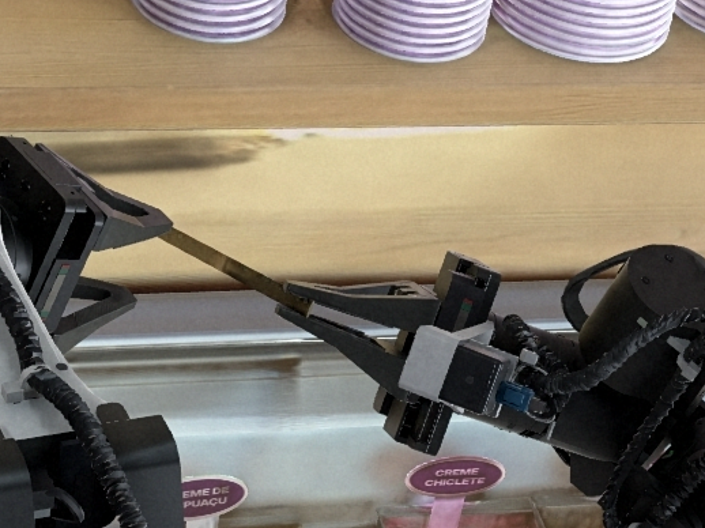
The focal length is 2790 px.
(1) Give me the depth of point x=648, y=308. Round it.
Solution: Depth: 1.4 meters.
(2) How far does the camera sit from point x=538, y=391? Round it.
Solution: 1.4 meters from the camera.
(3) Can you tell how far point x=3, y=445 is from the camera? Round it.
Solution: The camera is 1.1 meters from point x=3, y=445.
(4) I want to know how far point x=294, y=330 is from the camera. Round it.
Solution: Estimated at 1.9 meters.
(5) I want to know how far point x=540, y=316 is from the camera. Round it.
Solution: Depth: 2.0 meters.
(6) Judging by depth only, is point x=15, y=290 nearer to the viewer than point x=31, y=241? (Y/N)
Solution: Y
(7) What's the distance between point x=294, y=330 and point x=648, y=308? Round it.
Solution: About 0.6 meters, straight-line.
